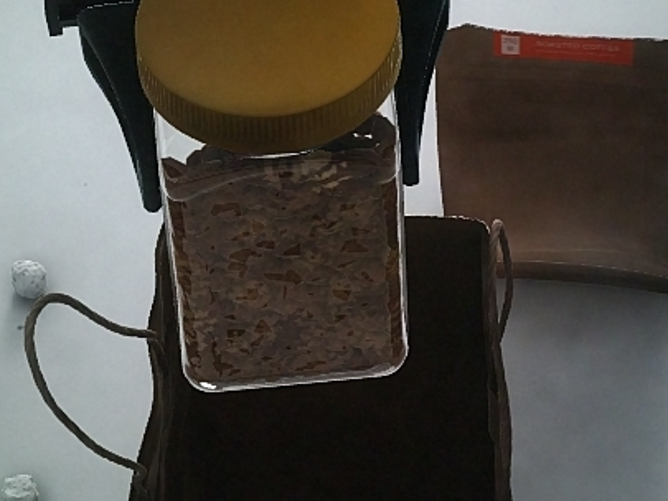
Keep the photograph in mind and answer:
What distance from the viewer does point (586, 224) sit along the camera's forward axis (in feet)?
5.223

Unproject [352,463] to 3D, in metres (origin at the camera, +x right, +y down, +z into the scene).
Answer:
(0.008, 0.093, 1.469)

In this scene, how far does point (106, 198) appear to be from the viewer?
1.697 m

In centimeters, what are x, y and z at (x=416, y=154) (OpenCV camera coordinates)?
(3.0, -3.5, 122.3)

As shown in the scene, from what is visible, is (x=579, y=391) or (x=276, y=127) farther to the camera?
(x=579, y=391)

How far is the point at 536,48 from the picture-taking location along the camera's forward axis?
1532 mm

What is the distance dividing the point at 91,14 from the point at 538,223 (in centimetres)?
42.1

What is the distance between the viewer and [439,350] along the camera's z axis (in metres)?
1.403

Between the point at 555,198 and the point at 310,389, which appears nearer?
the point at 310,389

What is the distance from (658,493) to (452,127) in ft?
0.640

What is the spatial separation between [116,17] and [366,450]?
0.999 feet

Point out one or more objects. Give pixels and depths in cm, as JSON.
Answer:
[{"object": "clear plastic jar", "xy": [268, 5], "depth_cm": 116.8}, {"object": "brown paper pouch", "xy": [607, 132], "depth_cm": 155.4}]

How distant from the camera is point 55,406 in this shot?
1.212m

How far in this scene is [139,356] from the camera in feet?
5.362

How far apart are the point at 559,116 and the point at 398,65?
397 mm

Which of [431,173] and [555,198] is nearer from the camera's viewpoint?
[555,198]

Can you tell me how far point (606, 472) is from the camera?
157.9cm

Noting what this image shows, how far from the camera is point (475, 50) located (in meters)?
1.538
